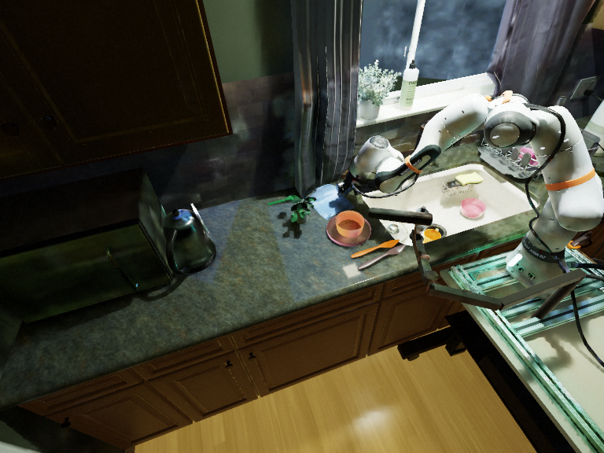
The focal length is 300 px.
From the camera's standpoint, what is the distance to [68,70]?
2.046 ft

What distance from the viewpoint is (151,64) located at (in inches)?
26.10

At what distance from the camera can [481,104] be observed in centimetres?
87.3

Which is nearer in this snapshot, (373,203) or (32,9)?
(32,9)

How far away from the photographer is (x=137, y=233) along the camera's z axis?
3.009 feet

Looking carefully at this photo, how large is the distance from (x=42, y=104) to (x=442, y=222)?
1621mm

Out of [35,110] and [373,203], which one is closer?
[35,110]

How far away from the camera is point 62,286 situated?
37.70 inches

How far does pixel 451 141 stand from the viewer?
0.965 metres

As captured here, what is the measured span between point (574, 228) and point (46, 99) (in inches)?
54.09

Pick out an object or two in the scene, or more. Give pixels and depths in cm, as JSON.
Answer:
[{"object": "potted plant", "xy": [370, 106], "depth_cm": 132.1}, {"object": "pink plate", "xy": [350, 242], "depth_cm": 120.9}, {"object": "dish soap bottle", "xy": [409, 99], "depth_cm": 137.2}, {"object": "silver kettle", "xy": [178, 232], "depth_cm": 102.3}, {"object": "green leafy plant", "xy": [298, 208], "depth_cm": 122.9}]

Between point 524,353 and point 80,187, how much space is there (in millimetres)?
1556

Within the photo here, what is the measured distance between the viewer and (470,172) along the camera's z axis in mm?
1605

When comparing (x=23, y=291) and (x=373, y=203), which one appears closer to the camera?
(x=23, y=291)

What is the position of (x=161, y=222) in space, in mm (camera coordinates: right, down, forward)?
(-547, -14, 1171)

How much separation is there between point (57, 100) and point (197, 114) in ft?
0.952

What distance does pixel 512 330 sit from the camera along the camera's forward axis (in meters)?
0.982

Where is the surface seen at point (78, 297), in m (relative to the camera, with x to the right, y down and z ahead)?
(-0.751, 0.239, 1.008)
